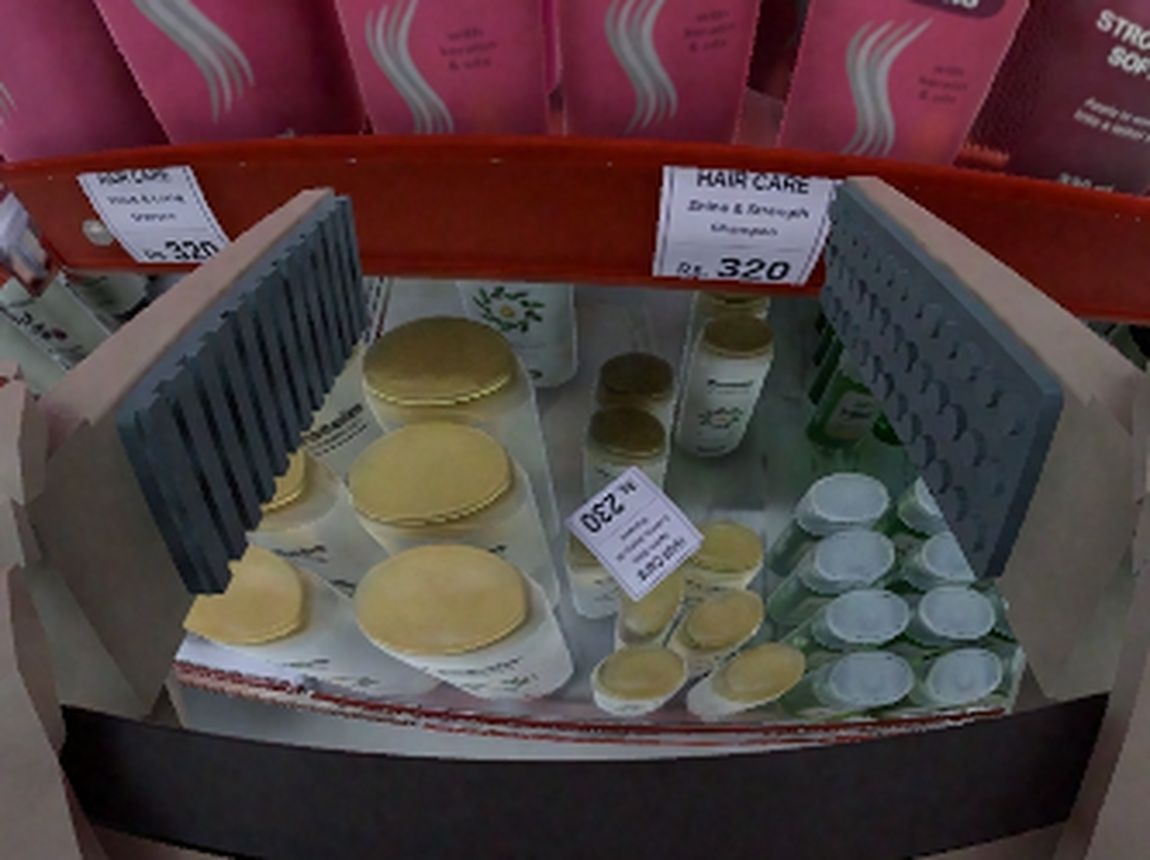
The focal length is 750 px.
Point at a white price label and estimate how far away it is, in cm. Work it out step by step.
Pixel: (647, 537)
Edges: (601, 493), (669, 569)
Size in pixels = √((669 - 601)² + (569 - 493)²) = 102 px
True size ≈ 4.5 cm
Depth = focal length × true size / size in pixels = 750 × 4.5 / 102 = 33.1 cm
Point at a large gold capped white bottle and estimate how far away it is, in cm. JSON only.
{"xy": [436, 481], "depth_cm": 24.2}
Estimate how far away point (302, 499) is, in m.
0.248
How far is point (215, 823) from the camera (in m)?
0.020
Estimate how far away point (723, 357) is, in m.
0.371
